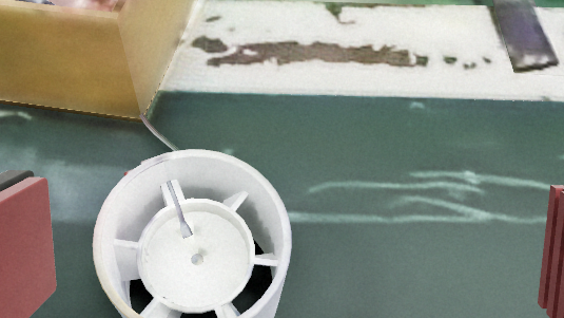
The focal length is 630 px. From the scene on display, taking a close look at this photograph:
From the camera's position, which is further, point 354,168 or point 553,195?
point 354,168

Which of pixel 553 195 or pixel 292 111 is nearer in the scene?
pixel 553 195

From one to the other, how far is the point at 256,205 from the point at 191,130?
0.066 m

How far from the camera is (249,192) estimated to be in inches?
7.74

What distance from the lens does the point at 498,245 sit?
24.1 cm

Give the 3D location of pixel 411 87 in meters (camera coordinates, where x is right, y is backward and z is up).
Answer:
(0.055, -0.269, 0.030)

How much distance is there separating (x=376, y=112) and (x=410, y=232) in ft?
0.175

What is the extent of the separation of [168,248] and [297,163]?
7.3 cm

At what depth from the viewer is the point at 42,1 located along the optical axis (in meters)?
0.239

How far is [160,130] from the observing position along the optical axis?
0.252 metres

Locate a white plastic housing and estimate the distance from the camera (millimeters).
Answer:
[156,220], 193 millimeters

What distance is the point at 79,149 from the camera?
0.245m

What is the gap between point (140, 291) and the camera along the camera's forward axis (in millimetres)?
223

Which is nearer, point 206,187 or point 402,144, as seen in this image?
point 206,187

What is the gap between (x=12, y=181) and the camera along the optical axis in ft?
0.336

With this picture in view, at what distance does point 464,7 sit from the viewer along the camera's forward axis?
0.290 meters

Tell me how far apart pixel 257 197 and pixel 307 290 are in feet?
0.172

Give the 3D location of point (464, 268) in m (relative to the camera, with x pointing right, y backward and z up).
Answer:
(0.069, -0.236, -0.041)
